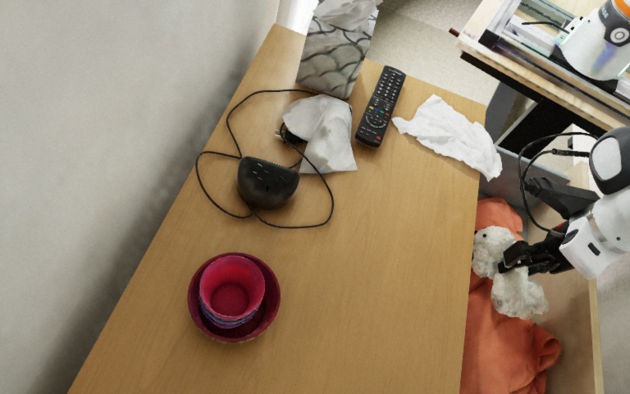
distance camera to the black remote control @ x=388, y=79 - 0.887 m
front-most of the spot at x=571, y=130, the spot at x=273, y=353 - the spot at x=273, y=353
camera depth of the patterned tissue box @ x=327, y=54 - 0.789 m
dist the patterned tissue box @ x=327, y=54 to the black remote control @ x=388, y=79 - 0.158 m
the flat white paper towel @ x=467, y=136/the spot at x=19, y=29 farther from lens - the flat white paper towel @ x=467, y=136
the spot at x=276, y=183 camera range - 0.686 m
the spot at x=15, y=249 z-depth - 0.396 m
